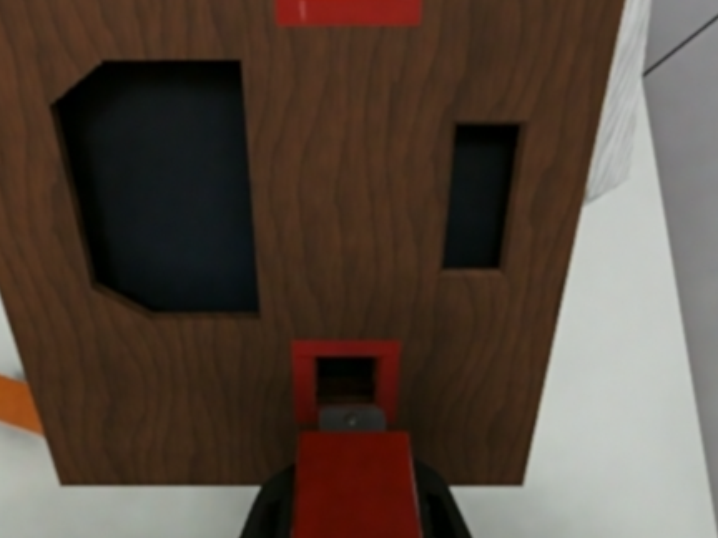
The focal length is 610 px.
Straight-line distance, pixel [206, 146] to the red block near [368, 503]: 8.2 cm.
Straight-line distance, pixel [534, 259] to pixel [55, 386]: 12.0 cm.
Straight-line distance, pixel [82, 520] to pixel [190, 70]: 19.2 cm.
Straight-line distance, pixel [133, 357] to pixel [607, 351]: 29.3 cm.
